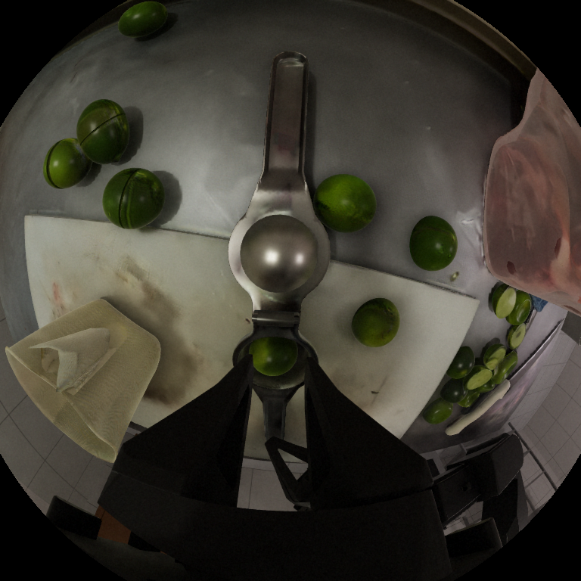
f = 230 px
Question: Camera distance of the knife at pixel column 462, row 424 in m? Number only.
Answer: 0.253

Question: Camera distance of the silver metal citrus squeezer at pixel column 297, row 248 in m? Number only.
Answer: 0.127

Question: Camera distance of the cream container at pixel column 83, row 399 in m? Number only.
Answer: 0.093

Question: Camera distance of the green lime at pixel column 338, row 197 in m? Number only.
Answer: 0.147

Question: Camera distance of pixel column 250, row 250 in m? Number only.
Answer: 0.130

Question: Camera distance of pixel column 359, row 281 in m? Number only.
Answer: 0.181

